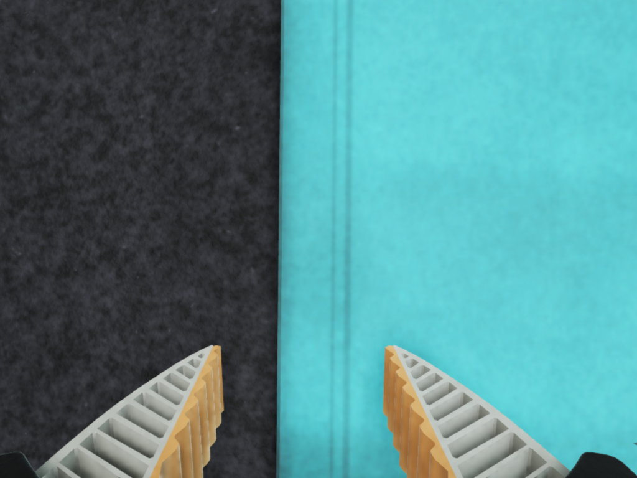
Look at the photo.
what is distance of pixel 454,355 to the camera Approximately 105 mm.
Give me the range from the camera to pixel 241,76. Approximately 114 mm.
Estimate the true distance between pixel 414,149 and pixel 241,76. Straight line: 53 mm.
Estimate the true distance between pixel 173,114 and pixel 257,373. Roughly 77 mm in a straight line.
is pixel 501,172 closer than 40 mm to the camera No.
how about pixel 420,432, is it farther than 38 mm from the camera Yes.
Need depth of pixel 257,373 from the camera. The depth is 113 mm.
